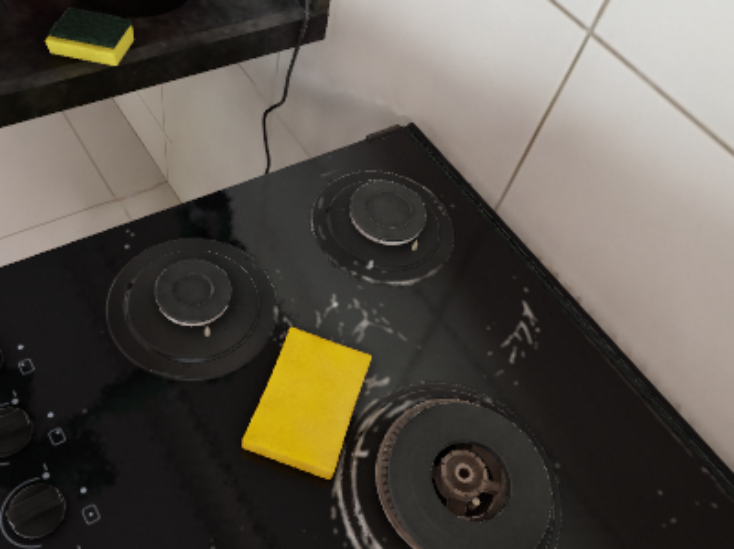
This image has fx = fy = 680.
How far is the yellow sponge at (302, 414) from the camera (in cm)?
61.3
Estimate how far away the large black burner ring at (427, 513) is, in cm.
54.3
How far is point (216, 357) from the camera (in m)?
0.620
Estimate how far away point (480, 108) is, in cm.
75.0
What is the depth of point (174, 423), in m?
0.581
